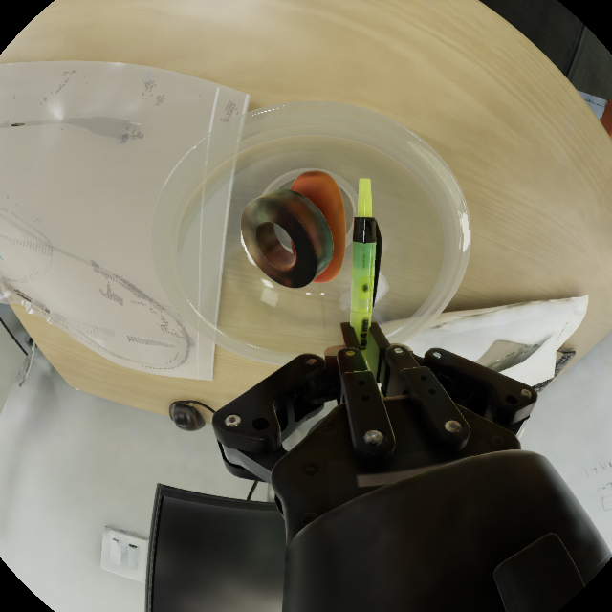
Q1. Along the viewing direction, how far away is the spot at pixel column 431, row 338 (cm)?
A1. 25.0 centimeters from the camera.

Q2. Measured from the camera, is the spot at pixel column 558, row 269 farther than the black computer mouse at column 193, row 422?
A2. No

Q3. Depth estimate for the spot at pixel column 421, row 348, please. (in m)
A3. About 0.258 meters from the camera.

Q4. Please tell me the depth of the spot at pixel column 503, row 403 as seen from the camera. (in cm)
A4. It's roughly 8.0 centimeters from the lens.

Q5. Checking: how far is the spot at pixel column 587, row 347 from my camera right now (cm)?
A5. It's roughly 37.1 centimeters from the lens.

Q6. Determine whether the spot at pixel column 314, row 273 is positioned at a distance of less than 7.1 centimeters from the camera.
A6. No

